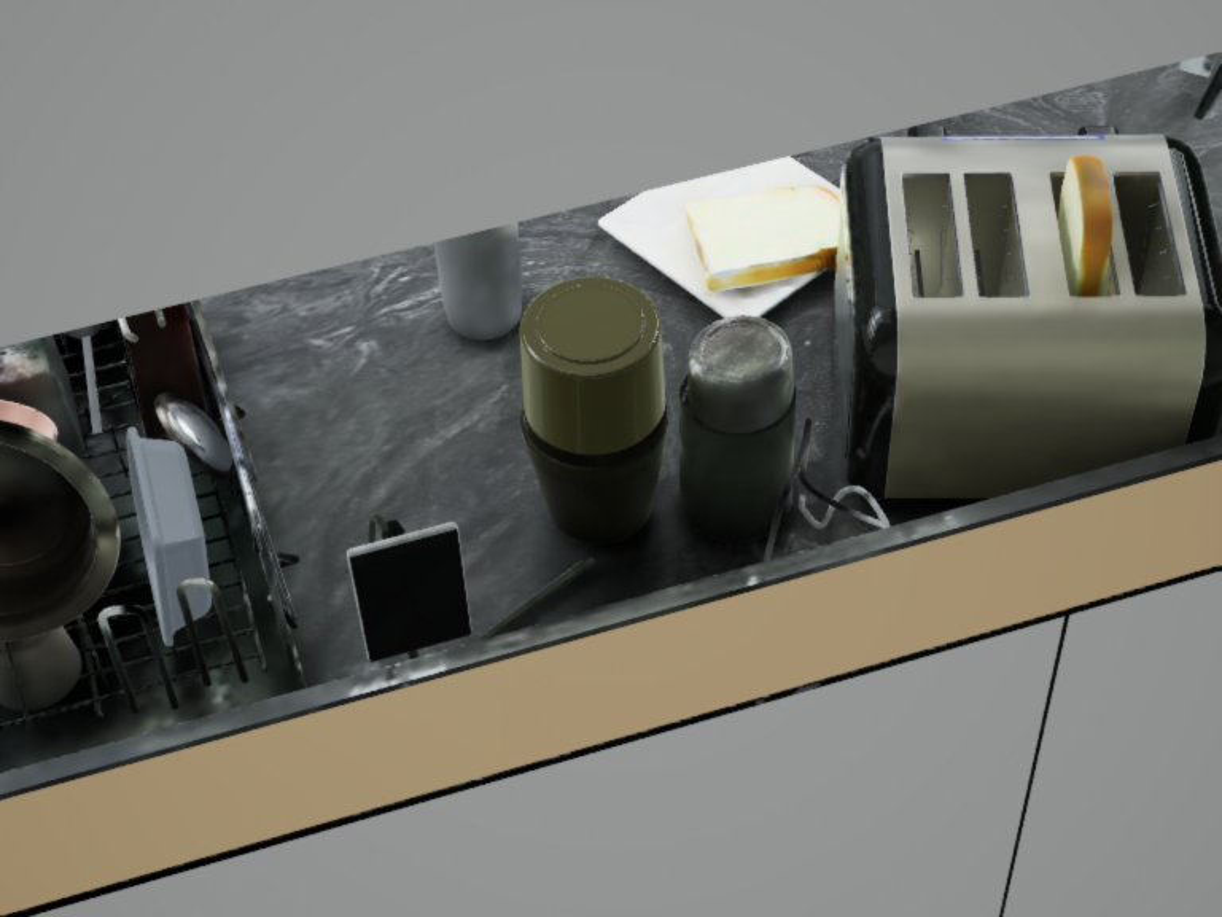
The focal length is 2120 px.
(1) For my lab report, what is the width of the canister lid at x=747, y=395, in metres? Answer in a sentence.
Solution: I'd put it at 0.08 meters.
